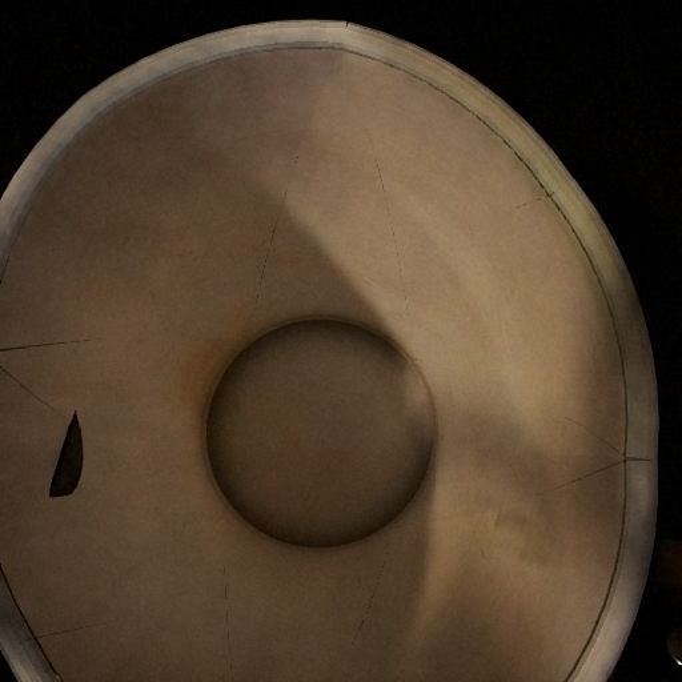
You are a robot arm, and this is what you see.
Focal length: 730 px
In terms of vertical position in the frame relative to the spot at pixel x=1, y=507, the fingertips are further up.
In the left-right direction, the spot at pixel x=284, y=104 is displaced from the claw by 0.003 metres to the left.
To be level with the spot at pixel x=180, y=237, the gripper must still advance 0.016 metres.
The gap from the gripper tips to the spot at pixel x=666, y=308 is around 0.120 metres.
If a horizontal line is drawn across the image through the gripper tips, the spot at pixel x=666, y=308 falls above it.
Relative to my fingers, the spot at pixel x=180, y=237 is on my left.
